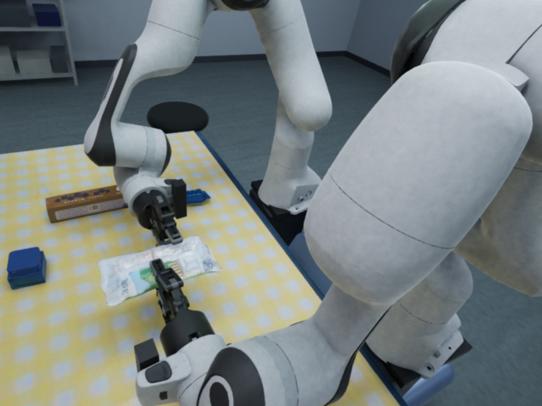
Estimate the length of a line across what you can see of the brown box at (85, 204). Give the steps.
Real span ≈ 6.9 cm
Opposite edges: (82, 190), (88, 215)
Span in the image = √((88 − 82)² + (215 − 190)²) = 26 px
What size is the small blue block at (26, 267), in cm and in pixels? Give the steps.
Real span ≈ 8.3 cm
Opposite edges: (7, 271), (46, 264)
Span in the image = √((46 − 7)² + (271 − 264)²) = 40 px
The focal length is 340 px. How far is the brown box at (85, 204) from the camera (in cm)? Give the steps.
Depth = focal length × real span ÷ span in the image = 340 × 6.9 ÷ 26 = 90.2 cm
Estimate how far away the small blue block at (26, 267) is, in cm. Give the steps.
Depth = focal length × real span ÷ span in the image = 340 × 8.3 ÷ 40 = 70.6 cm
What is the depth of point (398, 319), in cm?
64.3
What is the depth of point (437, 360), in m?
0.691
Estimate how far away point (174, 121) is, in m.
1.997
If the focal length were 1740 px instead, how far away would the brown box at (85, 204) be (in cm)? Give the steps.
Depth = focal length × real span ÷ span in the image = 1740 × 6.9 ÷ 26 = 461.8 cm
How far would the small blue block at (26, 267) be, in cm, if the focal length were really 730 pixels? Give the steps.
Depth = focal length × real span ÷ span in the image = 730 × 8.3 ÷ 40 = 151.5 cm
